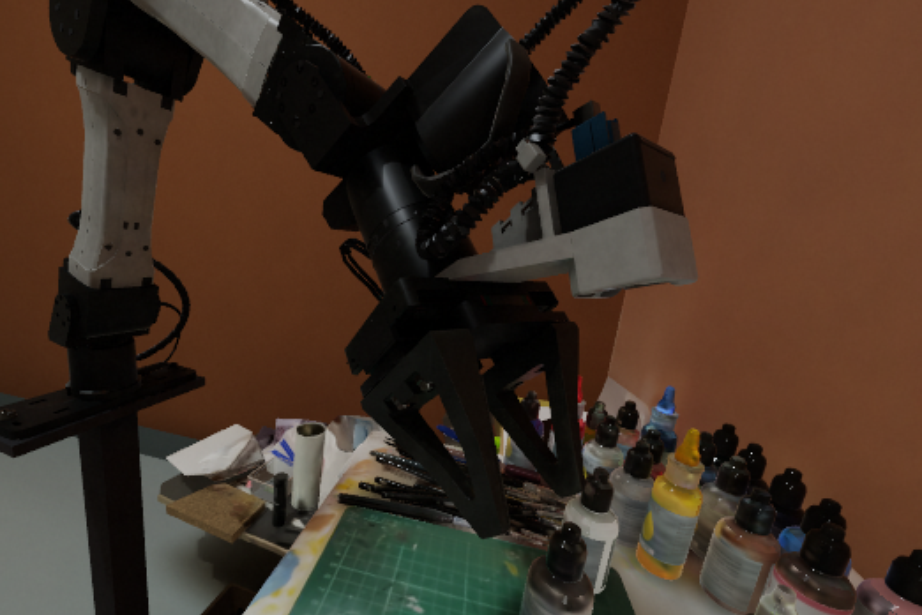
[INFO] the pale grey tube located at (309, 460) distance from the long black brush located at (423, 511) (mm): 700
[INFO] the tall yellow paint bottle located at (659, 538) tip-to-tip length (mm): 119
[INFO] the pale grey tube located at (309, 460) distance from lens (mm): 956
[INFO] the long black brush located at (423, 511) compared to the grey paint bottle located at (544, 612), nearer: grey paint bottle
